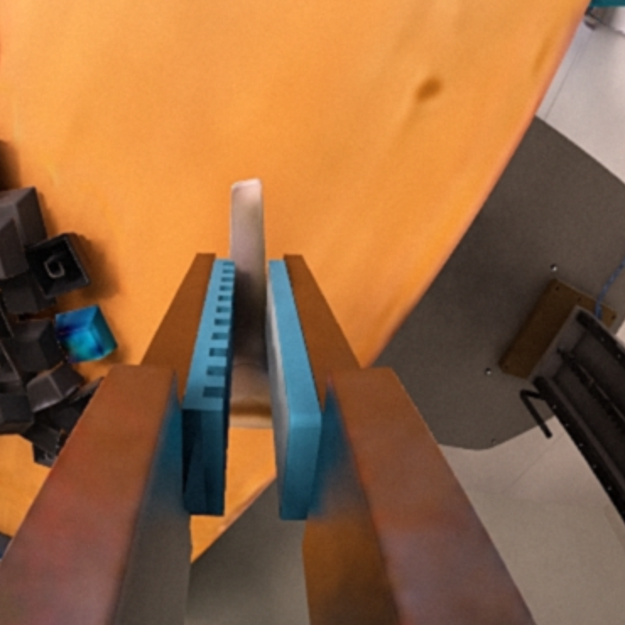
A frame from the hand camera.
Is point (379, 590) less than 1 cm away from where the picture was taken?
no
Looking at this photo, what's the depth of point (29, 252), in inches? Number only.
4.5
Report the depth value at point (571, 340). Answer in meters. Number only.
0.608
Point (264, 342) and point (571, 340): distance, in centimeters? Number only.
66.4
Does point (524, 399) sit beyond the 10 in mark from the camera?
yes
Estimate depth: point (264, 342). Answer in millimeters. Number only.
91
